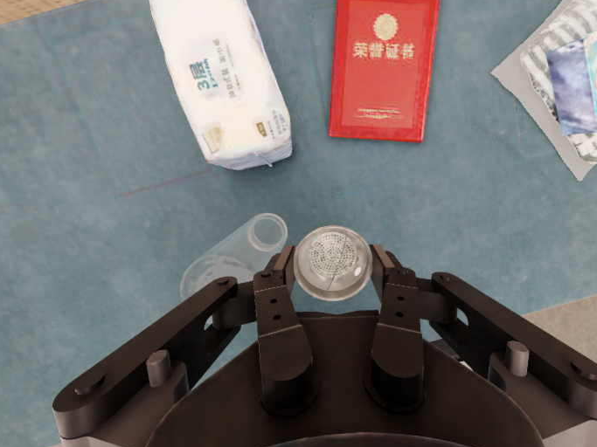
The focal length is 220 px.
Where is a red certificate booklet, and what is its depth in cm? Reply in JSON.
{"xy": [392, 32], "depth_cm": 33.4}
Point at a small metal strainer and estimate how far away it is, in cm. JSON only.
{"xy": [318, 271], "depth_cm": 15.7}
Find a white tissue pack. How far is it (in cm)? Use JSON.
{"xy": [205, 27], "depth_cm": 24.6}
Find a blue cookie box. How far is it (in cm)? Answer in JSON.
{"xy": [590, 108], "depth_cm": 31.6}
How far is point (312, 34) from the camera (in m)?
0.34
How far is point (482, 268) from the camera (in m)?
0.41
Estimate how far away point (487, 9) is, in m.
0.35
